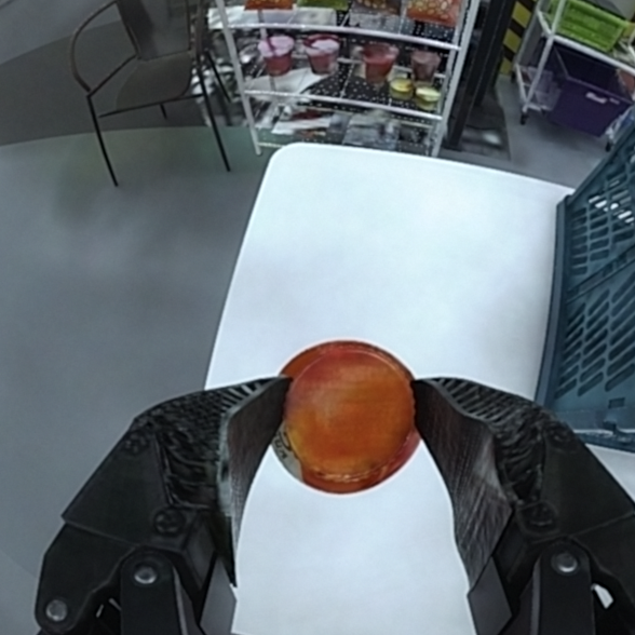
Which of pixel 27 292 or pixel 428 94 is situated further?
pixel 27 292

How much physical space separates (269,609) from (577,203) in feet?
1.892

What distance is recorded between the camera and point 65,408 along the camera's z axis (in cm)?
116.5

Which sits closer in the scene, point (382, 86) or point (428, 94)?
point (428, 94)

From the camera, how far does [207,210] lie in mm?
1345

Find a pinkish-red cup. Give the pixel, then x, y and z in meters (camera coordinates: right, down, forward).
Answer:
(320,65), at (-0.002, -0.840, 1.009)

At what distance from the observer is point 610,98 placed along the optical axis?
961 millimetres

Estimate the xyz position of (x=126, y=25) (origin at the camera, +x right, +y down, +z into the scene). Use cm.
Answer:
(-85.3, -122.6, 104.7)

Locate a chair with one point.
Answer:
[157, 32]

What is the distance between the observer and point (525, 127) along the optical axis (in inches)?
53.36

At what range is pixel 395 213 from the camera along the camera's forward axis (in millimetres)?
399

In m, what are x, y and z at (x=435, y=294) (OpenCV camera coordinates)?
(0.125, -0.024, 0.371)

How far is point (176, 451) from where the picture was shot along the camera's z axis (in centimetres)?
6.7

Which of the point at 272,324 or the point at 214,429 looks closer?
the point at 214,429

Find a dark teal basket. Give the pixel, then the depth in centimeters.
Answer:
(596, 342), 33.4 centimeters

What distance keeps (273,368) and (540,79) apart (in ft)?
5.914

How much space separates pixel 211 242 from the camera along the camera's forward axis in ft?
4.268

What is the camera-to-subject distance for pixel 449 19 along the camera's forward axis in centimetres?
73.7

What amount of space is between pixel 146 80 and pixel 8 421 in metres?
1.584

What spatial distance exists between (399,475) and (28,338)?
1.662 metres
